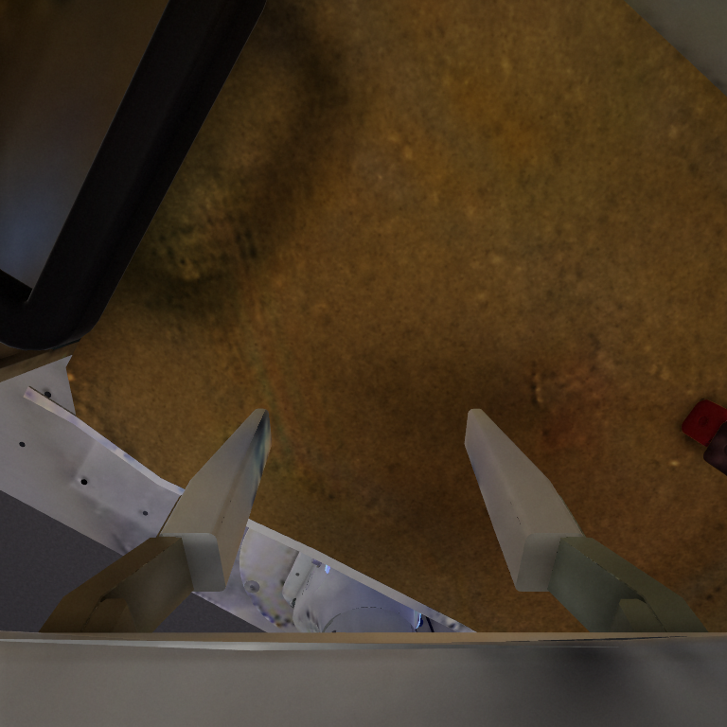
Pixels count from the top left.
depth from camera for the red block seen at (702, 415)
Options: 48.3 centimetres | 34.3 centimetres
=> 34.3 centimetres
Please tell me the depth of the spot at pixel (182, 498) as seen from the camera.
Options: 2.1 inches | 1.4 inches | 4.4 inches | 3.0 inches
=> 4.4 inches
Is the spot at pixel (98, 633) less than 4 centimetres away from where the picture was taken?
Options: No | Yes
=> No
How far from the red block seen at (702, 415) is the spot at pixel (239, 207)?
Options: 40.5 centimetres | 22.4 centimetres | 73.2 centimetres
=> 40.5 centimetres
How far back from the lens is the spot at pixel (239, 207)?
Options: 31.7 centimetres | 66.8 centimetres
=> 31.7 centimetres
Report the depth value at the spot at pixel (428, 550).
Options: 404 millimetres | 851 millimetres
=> 404 millimetres
